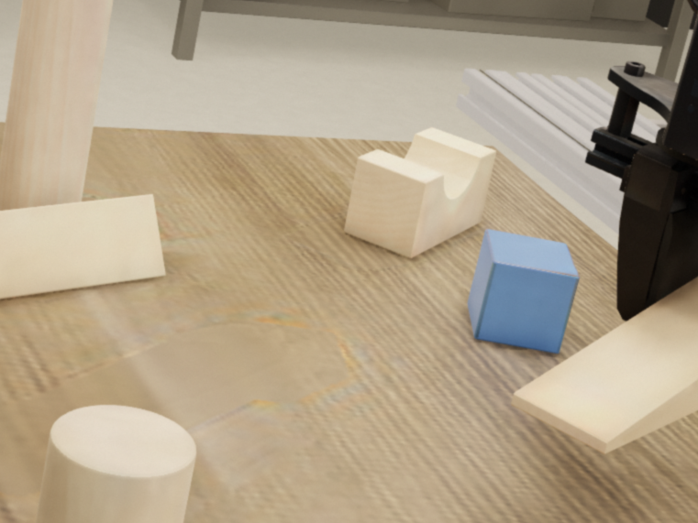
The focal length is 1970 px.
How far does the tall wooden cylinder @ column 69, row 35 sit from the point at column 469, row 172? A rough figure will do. Roughly 0.17 m
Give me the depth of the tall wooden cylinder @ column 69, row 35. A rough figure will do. Roughly 0.64 m
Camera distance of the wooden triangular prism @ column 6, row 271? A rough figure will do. Roughly 0.61 m
